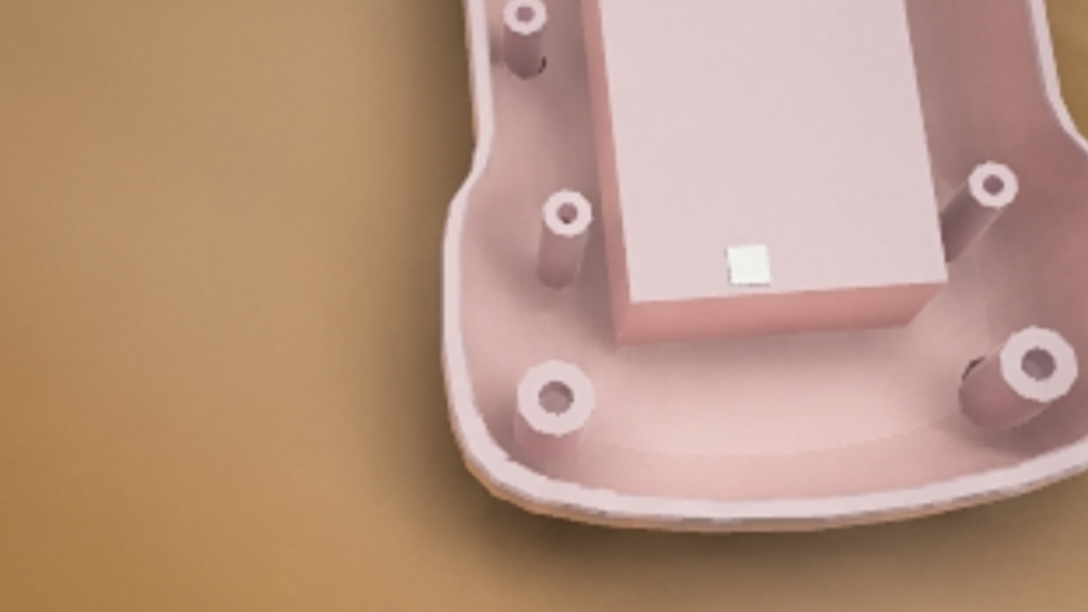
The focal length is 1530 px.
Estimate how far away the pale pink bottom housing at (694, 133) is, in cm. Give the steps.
True size ≈ 4.6 cm
Edges: (476, 148), (1066, 108)
Size in pixels = √((1066 - 476)² + (148 - 108)²) = 591 px
Distance from the camera = focal length · true size / size in pixels = 1530 · 4.6 / 591 = 11.9 cm
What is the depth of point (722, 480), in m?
0.124
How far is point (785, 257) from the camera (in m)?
0.118
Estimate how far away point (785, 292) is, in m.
0.117
